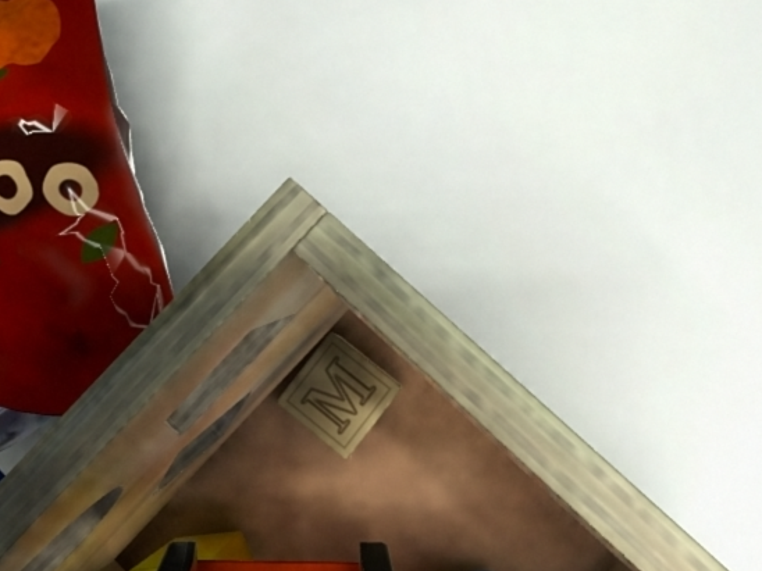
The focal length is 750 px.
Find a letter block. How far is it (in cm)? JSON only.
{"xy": [353, 386], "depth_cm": 23.4}
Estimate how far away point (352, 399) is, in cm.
23.4
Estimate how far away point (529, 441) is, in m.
0.124
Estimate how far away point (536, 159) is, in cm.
27.3
